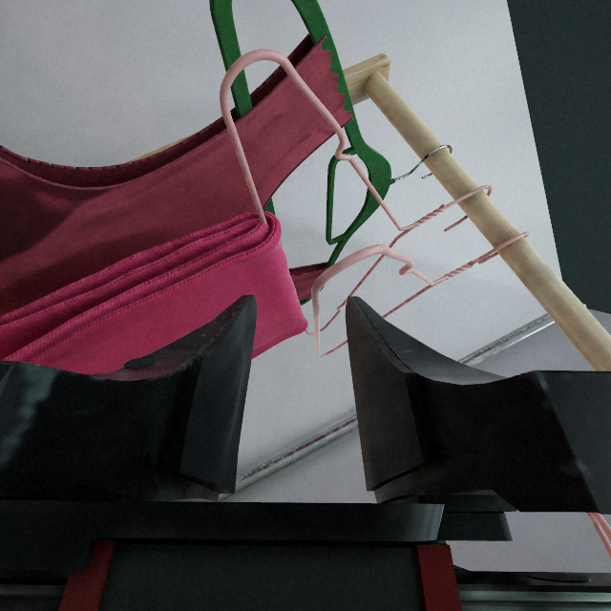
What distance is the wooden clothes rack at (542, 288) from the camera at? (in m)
0.291m from the camera.
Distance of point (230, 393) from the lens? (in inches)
It's about 3.7in away.
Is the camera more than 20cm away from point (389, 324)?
No.
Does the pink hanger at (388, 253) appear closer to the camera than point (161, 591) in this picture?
No.
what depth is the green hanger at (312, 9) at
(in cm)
It's roughly 16.9cm from the lens.
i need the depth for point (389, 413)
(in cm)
The camera is 8.4cm from point (389, 413).
